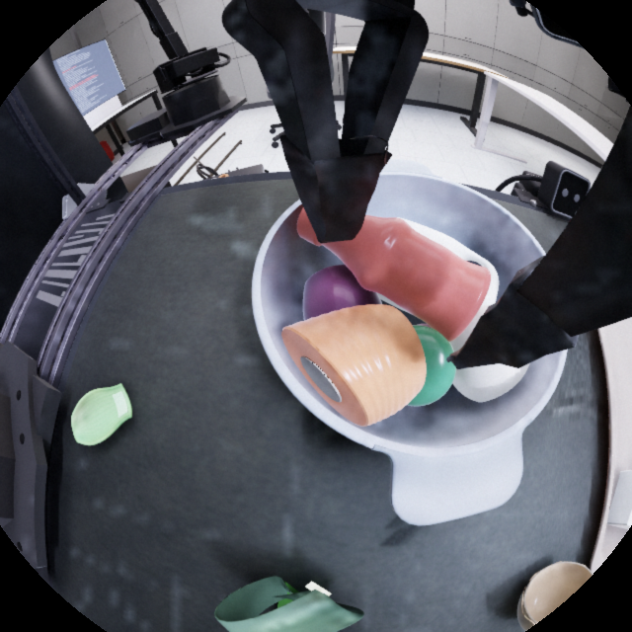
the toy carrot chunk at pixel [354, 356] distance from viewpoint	5.8 cm
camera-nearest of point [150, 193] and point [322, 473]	point [322, 473]
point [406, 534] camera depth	8.1 cm
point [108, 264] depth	18.4 cm
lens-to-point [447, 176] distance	141.3 cm
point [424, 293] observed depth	8.0 cm
